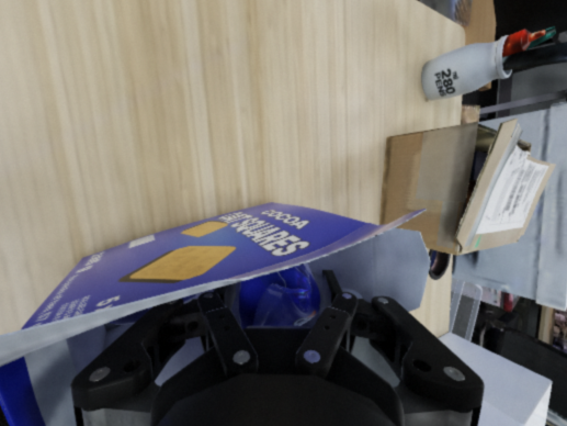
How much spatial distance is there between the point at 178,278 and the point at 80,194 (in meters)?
0.13

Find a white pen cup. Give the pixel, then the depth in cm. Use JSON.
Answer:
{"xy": [442, 68], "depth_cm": 36.3}

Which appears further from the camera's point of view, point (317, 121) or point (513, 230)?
point (513, 230)

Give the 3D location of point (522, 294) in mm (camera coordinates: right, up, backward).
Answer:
(640, -218, -640)

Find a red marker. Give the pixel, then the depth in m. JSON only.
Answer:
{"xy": [521, 42], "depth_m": 0.302}

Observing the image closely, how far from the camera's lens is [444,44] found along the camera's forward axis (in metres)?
0.42

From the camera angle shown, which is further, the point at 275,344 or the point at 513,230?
the point at 513,230

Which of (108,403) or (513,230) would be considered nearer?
(108,403)

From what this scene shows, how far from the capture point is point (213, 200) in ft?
0.76

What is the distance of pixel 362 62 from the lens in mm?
319

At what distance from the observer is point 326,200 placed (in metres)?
0.31

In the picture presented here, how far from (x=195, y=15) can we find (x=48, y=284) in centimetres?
25.1

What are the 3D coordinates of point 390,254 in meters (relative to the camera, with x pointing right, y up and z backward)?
(0.068, -0.026, -0.151)

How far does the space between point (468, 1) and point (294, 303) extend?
94.6cm

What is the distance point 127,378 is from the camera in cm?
8.0

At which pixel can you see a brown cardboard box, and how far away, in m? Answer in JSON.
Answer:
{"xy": [469, 205], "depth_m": 0.260}

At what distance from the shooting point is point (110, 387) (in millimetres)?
78

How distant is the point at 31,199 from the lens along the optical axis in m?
0.16

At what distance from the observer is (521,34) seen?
0.987ft

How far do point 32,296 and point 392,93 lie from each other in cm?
46.8
